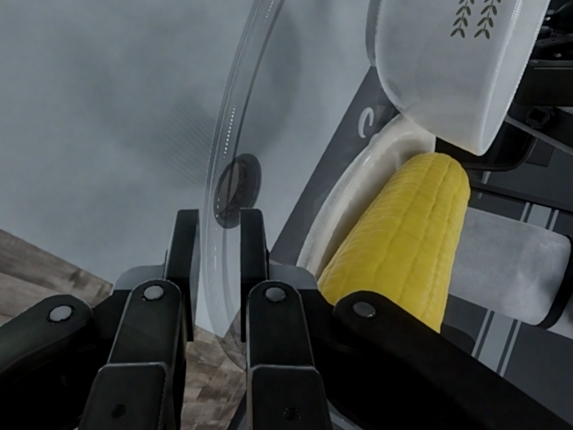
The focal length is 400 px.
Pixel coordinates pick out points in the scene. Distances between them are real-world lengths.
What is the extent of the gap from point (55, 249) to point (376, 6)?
0.188 metres

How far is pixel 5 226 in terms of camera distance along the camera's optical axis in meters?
0.168

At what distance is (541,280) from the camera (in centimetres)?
46.9

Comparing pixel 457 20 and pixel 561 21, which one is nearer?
pixel 457 20

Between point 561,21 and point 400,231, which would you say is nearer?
point 400,231

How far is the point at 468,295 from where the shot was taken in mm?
497

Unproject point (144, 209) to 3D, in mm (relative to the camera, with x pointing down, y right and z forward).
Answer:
(-3, -91, 242)

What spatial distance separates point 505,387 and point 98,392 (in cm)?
6.6

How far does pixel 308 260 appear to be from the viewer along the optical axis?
0.153 meters

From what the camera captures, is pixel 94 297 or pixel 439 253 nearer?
pixel 439 253

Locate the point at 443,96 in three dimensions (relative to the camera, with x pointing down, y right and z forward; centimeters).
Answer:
(-3.9, 5.0, 13.6)

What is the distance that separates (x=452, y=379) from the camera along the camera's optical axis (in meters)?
0.072

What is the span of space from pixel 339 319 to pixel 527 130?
1.378ft

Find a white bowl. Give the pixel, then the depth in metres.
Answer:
[429,53], 0.130 metres

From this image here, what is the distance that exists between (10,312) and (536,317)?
44.05 inches

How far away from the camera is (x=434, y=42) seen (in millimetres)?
127

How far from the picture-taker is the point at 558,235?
1.655ft

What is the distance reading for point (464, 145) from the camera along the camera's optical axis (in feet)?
0.503
